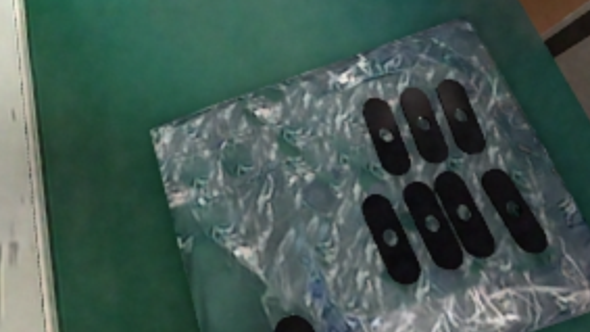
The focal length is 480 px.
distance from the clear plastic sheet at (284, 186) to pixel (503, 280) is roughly 10.9 centimetres
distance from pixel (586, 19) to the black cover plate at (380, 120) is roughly 21.1 centimetres
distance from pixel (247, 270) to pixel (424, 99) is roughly 13.2 centimetres
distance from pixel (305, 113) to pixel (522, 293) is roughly 12.8 centimetres
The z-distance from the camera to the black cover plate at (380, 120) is 26.7 centimetres.
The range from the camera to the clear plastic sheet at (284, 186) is 24.9 centimetres.
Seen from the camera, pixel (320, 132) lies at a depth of 26.1 centimetres.
